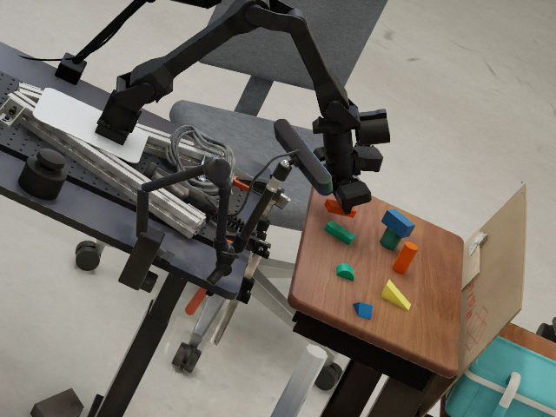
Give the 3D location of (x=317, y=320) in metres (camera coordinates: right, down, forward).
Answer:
(0.074, 0.208, 4.113)

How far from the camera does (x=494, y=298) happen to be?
4.267 metres

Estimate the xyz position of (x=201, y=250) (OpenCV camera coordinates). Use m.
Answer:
(-0.144, 0.080, 4.183)

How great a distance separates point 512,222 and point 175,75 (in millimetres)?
785

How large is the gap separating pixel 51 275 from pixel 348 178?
1234mm

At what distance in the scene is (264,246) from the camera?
13.832 feet

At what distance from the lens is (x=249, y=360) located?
5.419m

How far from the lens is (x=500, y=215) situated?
4.616 meters

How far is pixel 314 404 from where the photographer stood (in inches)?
211.41

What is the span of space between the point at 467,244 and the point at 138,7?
85.1 centimetres

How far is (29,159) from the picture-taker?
4085 mm

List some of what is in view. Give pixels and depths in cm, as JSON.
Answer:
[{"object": "small blue triangular block", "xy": [366, 308], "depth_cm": 413.5}, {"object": "stop switch", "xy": [47, 170], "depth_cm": 406.9}, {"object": "green block", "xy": [391, 238], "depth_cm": 442.4}, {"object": "orange-red cylinder", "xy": [406, 255], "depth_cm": 434.3}, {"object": "orange rectangular block", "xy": [330, 207], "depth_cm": 439.8}]

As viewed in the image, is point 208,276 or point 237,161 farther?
point 237,161

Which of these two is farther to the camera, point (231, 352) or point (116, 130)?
point (231, 352)

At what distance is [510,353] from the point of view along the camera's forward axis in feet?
14.062

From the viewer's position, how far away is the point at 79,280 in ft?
17.700

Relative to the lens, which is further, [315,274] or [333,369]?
[333,369]

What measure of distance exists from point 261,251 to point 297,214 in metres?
0.975
